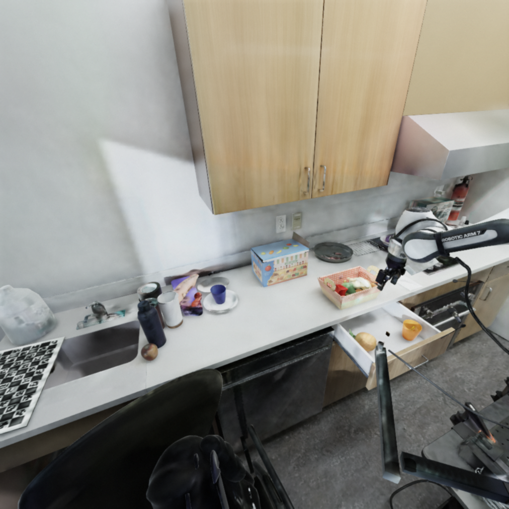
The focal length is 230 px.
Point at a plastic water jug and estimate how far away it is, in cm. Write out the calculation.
Position in the image: (27, 318)
Edge pixels: (4, 285), (39, 338)
Span in pixels = sqrt((39 - 4)^2 + (338 - 285)^2) = 64 px
Actual span ≈ 27.3 cm
Depth = focal length * actual span / span in pixels = 230 * 27.3 / 64 = 98.1 cm
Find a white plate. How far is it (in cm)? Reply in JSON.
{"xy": [214, 307], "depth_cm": 117.6}
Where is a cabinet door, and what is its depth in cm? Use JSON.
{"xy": [362, 158], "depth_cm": 105.5}
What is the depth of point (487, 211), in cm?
182.9
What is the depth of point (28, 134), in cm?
89.7
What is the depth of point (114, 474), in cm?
73.7
